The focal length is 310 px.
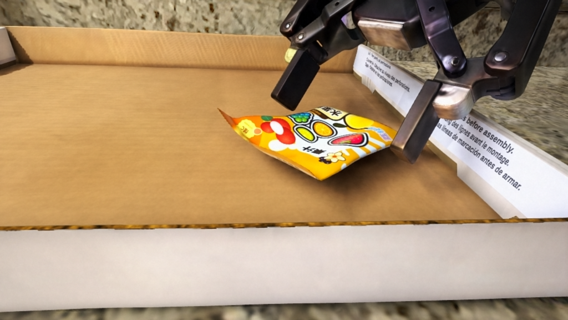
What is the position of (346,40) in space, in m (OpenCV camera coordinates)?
(0.042, -0.080, 0.209)

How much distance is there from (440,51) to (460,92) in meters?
0.022

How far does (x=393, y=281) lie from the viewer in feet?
0.333

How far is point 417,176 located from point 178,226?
14.4cm

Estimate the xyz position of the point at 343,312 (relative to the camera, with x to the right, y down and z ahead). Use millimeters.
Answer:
(21, 53, 107)

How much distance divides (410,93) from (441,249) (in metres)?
0.175

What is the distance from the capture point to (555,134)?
0.256 meters

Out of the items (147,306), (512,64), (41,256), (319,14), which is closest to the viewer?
(41,256)

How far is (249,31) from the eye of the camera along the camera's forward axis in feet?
1.489

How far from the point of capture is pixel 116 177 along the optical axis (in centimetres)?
16.5

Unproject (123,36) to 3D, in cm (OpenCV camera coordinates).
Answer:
(-18.2, -14.0, 35.2)

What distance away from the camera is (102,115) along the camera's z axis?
237 millimetres

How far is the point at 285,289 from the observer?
0.332ft

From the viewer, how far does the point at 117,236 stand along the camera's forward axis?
0.080m

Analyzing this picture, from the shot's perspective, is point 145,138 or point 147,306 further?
point 145,138

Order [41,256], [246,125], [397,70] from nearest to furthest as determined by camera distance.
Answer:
[41,256]
[246,125]
[397,70]

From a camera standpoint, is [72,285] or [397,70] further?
[397,70]

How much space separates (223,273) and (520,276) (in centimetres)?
9.8

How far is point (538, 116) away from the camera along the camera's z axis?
0.293 m

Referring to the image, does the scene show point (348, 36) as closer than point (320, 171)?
No

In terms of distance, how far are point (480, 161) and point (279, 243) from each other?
0.133m

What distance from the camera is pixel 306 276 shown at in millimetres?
97

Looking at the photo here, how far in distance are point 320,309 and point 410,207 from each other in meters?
0.073
